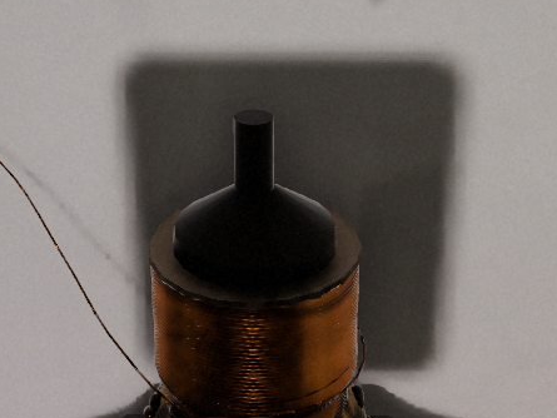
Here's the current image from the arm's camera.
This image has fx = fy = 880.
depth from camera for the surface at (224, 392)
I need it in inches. Its depth is about 3 in.
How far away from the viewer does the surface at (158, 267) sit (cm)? It's roughly 9 cm from the lens.
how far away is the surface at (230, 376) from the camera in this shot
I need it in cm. 9 cm, roughly.
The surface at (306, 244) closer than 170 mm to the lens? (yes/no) Yes
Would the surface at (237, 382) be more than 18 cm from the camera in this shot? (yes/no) No
